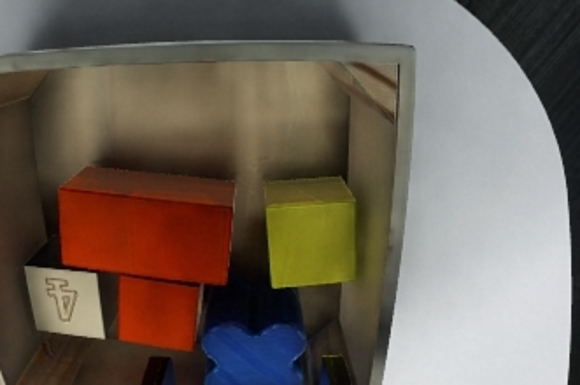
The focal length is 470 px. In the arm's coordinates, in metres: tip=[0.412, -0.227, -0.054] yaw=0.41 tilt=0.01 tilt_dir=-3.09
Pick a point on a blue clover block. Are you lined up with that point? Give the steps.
Blue clover block: at (235, 336)
Spot straight below the gripper: (247, 348)
Error right in the image ~ -0.003 m
Error up in the image ~ 0.005 m
Image right, in the arm's axes = (cos(yaw), sin(yaw)) = (cos(0.41), sin(0.41)) = (0.917, 0.399)
Image up, in the arm's axes = (-sin(yaw), cos(yaw)) = (-0.399, 0.917)
Move = error right * image right + error up * image up = -0.003 * (0.917, 0.399) + 0.005 * (-0.399, 0.917) = (-0.005, 0.003) m
Target = tip + move = (0.412, -0.227) + (-0.005, 0.003) = (0.407, -0.224) m
Distance to move = sqrt((-0.005)**2 + 0.003**2) = 0.006 m
Lined up (within 0.02 m)? 0.006 < 0.02, so yes
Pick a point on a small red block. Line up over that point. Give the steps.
Small red block: at (155, 305)
Spot straight below the gripper: (247, 348)
Error right in the image ~ -0.032 m
Error up in the image ~ 0.011 m
Image right, in the arm's axes = (cos(yaw), sin(yaw)) = (cos(0.41), sin(0.41)) = (0.917, 0.399)
Image up, in the arm's axes = (-sin(yaw), cos(yaw)) = (-0.399, 0.917)
Move = error right * image right + error up * image up = -0.032 * (0.917, 0.399) + 0.011 * (-0.399, 0.917) = (-0.034, -0.003) m
Target = tip + move = (0.412, -0.227) + (-0.034, -0.003) = (0.378, -0.230) m
Distance to move = sqrt((-0.034)**2 + (-0.003)**2) = 0.034 m
Lined up before the move (within 0.02 m)? 0.034 >= 0.02, so no
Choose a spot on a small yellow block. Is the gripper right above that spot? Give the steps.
Small yellow block: at (318, 205)
Spot straight below the gripper: (247, 348)
Error right in the image ~ 0.022 m
Error up in the image ~ 0.049 m
Image right, in the arm's axes = (cos(yaw), sin(yaw)) = (cos(0.41), sin(0.41)) = (0.917, 0.399)
Image up, in the arm's axes = (-sin(yaw), cos(yaw)) = (-0.399, 0.917)
Move = error right * image right + error up * image up = 0.022 * (0.917, 0.399) + 0.049 * (-0.399, 0.917) = (0.001, 0.054) m
Target = tip + move = (0.412, -0.227) + (0.001, 0.054) = (0.413, -0.173) m
Distance to move = sqrt(0.001**2 + 0.054**2) = 0.054 m
Lined up (within 0.02 m)? 0.054 >= 0.02, so no
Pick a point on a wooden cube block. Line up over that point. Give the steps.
Wooden cube block: at (79, 312)
Spot straight below the gripper: (247, 348)
Error right in the image ~ -0.060 m
Error up in the image ~ 0.007 m
Image right, in the arm's axes = (cos(yaw), sin(yaw)) = (cos(0.41), sin(0.41)) = (0.917, 0.399)
Image up, in the arm's axes = (-sin(yaw), cos(yaw)) = (-0.399, 0.917)
Move = error right * image right + error up * image up = -0.060 * (0.917, 0.399) + 0.007 * (-0.399, 0.917) = (-0.058, -0.018) m
Target = tip + move = (0.412, -0.227) + (-0.058, -0.018) = (0.354, -0.245) m
Distance to move = sqrt((-0.058)**2 + (-0.018)**2) = 0.061 m
Lined up before the move (within 0.02 m)? 0.061 >= 0.02, so no
